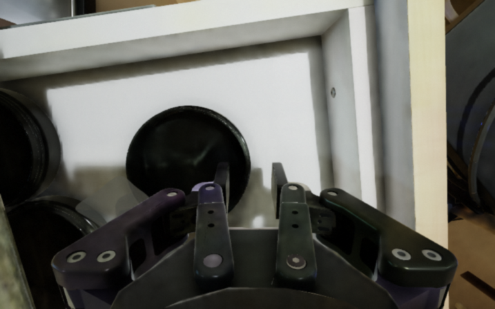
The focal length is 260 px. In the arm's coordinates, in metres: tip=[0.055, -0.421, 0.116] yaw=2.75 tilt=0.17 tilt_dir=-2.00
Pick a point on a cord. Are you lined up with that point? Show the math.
Cord: pixel (486, 121)
Spot straight below the gripper: (249, 167)
Gap right in the picture ~ 0.172 m
Gap up in the picture ~ 0.036 m
Picture right, in the arm's axes = (cos(yaw), sin(yaw)) = (cos(2.75), sin(2.75)) = (-0.924, 0.382)
Picture up, in the arm's axes = (-sin(yaw), cos(yaw)) = (-0.382, -0.924)
Move = gap right * picture right + gap up * picture up = 0.172 * (-0.924, 0.382) + 0.036 * (-0.382, -0.924) = (-0.173, 0.032) m
Goal = tip + move = (0.055, -0.421) + (-0.173, 0.032) = (-0.118, -0.389) m
Length of the move = sqrt((-0.173)**2 + 0.032**2) = 0.176 m
Lined up (within 0.02 m)? 0.176 >= 0.02, so no
